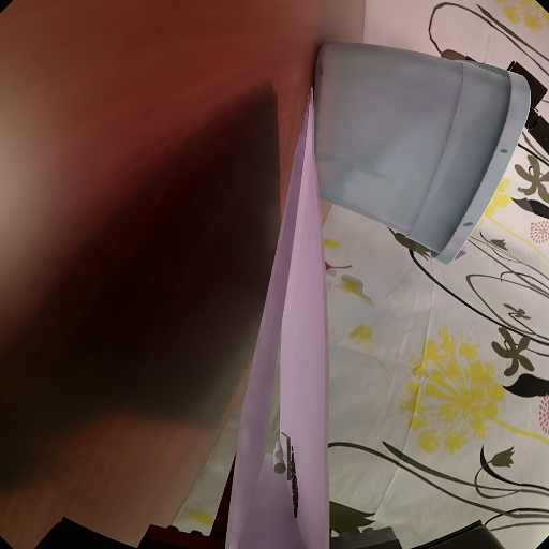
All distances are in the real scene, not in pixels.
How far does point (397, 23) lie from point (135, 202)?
0.662m

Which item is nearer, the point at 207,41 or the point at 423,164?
the point at 207,41

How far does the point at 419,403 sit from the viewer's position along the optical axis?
36.2cm

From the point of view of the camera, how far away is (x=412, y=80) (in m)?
0.182

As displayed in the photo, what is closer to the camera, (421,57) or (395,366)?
(421,57)

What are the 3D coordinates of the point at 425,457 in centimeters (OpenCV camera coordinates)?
(24.7, 29.9, 30.3)

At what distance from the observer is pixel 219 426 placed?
1.098ft

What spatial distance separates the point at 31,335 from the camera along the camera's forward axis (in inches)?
2.56

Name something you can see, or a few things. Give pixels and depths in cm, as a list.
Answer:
- light blue plastic bin (439,127): 20.2 cm
- purple folder (257,523): 6.2 cm

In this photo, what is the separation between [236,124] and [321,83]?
16.1 centimetres

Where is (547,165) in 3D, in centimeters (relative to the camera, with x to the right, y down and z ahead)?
(70.3, -28.0, 36.1)

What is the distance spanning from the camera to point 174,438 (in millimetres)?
204

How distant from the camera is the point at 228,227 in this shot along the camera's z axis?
18.9cm

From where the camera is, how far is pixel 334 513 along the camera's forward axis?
276 millimetres

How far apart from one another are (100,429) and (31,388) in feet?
0.200

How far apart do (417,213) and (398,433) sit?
0.338 metres

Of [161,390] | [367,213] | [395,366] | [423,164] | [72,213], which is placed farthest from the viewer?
[395,366]

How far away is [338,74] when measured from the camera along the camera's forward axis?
0.704 feet
